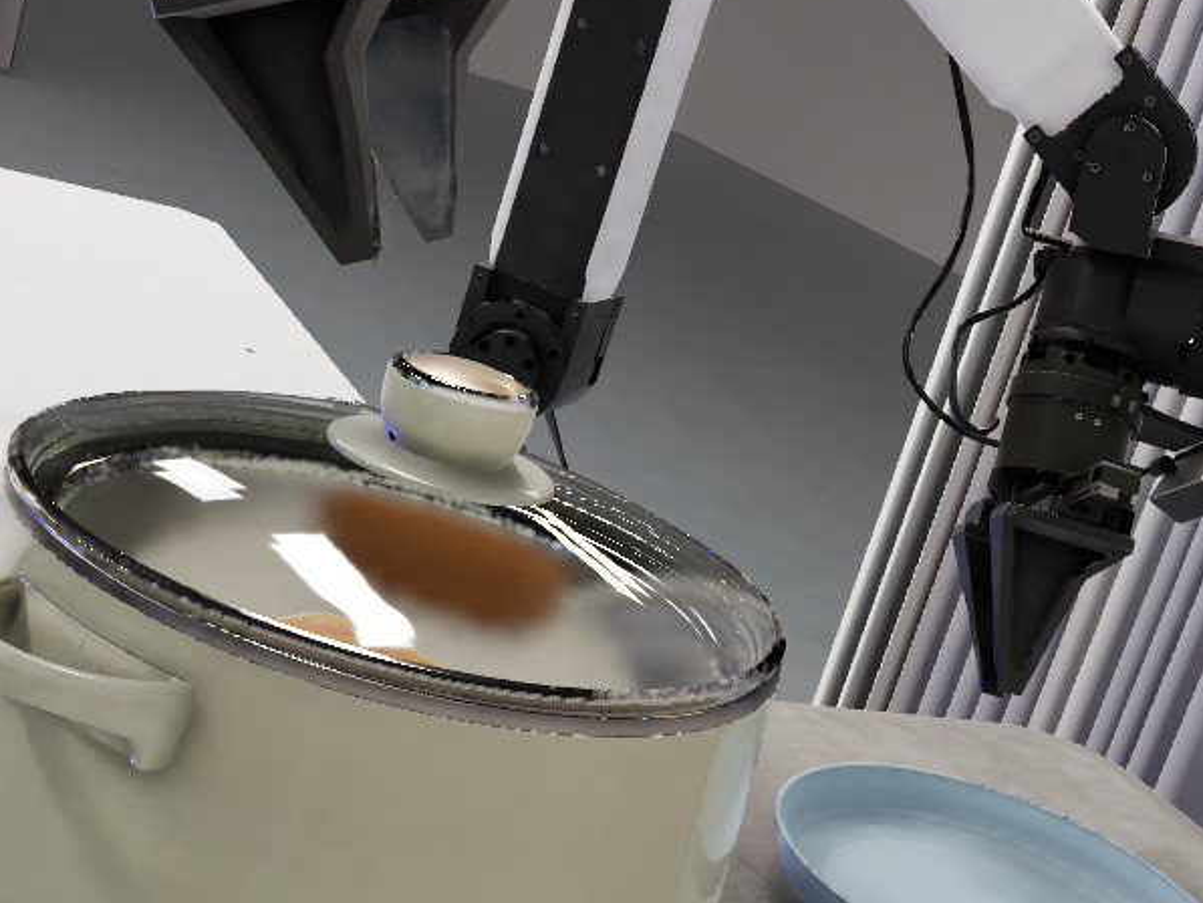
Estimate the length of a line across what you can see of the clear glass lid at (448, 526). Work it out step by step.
True size ≈ 23.1 cm
Edges: (40, 410), (781, 622)
Size in the image = √((781 - 40)² + (622 - 410)²) = 771 px
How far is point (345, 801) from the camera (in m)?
0.500
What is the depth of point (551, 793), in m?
0.518
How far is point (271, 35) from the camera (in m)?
0.526
